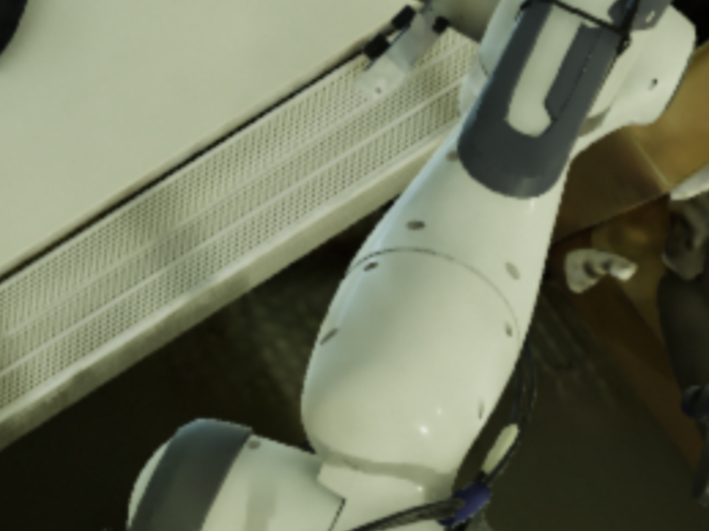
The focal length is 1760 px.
Q1. how far away is the spot at (275, 154) from the camera in this shot
(in feet) No need to be exact.
A1. 6

Q2. How far into the scene is the spot at (39, 195), counting from the camera in feet? No need to be exact.
A2. 5

Q3. How far does the camera sit from the spot at (576, 365) in feet? No need to be exact.
A3. 8

